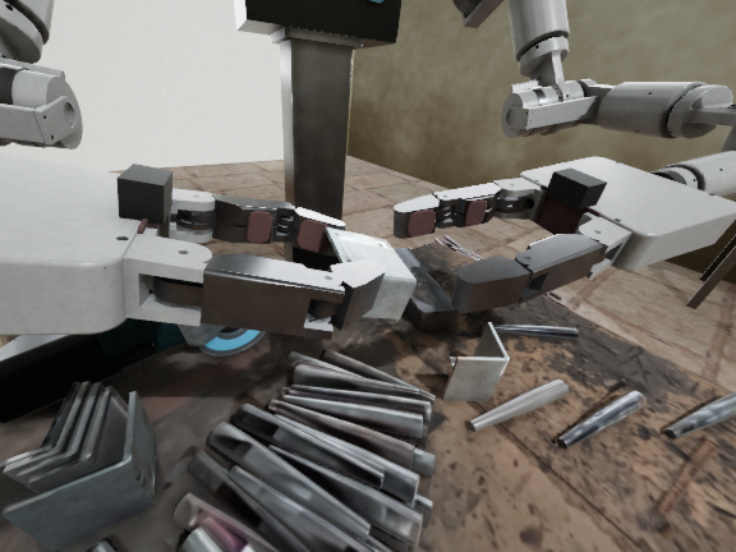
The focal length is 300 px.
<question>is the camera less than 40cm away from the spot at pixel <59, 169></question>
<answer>yep</answer>
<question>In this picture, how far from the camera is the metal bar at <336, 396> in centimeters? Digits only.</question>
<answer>33.1</answer>
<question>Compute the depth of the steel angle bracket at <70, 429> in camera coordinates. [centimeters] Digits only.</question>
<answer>22.1</answer>
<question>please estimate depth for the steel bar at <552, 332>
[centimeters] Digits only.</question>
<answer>50.1</answer>
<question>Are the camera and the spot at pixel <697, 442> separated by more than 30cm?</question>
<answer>yep</answer>
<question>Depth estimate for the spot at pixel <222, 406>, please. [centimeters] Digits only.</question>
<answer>33.6</answer>
